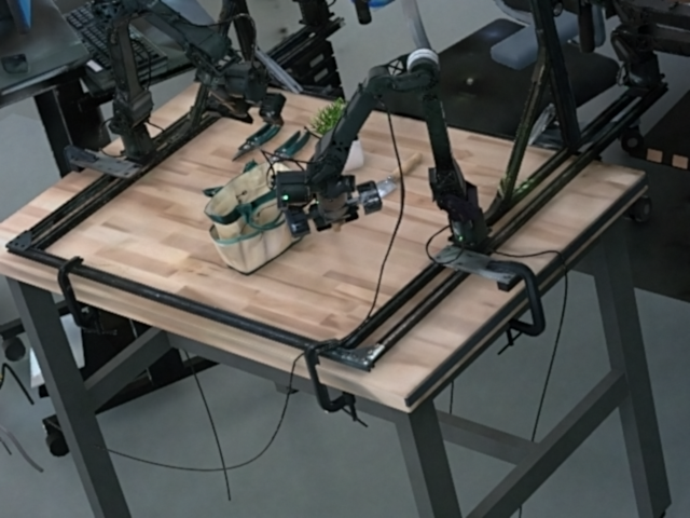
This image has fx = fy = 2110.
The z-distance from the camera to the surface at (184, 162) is 4.6 metres.
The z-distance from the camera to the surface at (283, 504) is 4.9 metres.
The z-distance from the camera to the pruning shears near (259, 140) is 4.5 metres.
